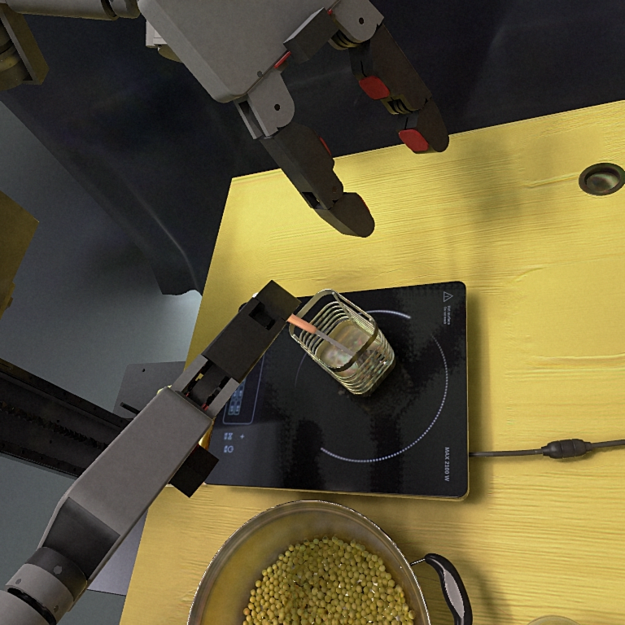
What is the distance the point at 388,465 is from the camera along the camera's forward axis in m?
0.63

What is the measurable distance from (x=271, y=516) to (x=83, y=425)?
61.7cm

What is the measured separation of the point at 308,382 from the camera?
72.2 cm

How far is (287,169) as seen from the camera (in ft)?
1.76

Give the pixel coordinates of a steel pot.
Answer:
[232,575]

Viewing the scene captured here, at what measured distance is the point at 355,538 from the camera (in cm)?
63.8

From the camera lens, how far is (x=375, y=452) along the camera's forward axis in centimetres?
64.0

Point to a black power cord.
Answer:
(572, 444)

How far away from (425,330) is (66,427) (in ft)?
2.44

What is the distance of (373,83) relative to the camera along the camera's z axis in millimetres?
545

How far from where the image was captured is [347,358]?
0.70m

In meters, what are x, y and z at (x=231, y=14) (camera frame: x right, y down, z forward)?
(-0.068, -0.252, 0.456)

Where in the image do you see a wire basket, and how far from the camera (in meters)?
(364, 335), 0.708 meters

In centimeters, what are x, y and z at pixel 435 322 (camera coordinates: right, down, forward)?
(15.8, 1.3, 69.2)

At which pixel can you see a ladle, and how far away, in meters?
(293,321), 0.642 meters

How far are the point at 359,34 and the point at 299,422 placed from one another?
0.45m

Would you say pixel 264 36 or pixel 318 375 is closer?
pixel 264 36

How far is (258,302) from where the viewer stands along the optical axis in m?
0.51

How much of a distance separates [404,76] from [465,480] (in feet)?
1.41

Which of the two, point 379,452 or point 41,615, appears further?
point 379,452

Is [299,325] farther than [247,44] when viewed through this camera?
Yes
